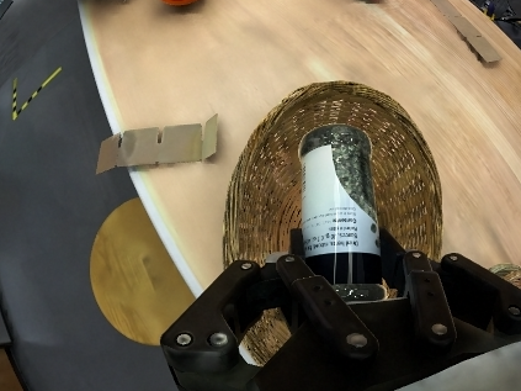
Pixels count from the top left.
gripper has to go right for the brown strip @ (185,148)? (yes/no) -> No
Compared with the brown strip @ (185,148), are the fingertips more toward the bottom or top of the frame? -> Bottom
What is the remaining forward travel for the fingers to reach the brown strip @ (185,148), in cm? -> 11.3 centimeters
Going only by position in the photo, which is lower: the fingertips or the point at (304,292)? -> The point at (304,292)
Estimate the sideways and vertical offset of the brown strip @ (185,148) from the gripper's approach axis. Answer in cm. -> Left: 13.2 centimeters, then up: 4.8 centimeters
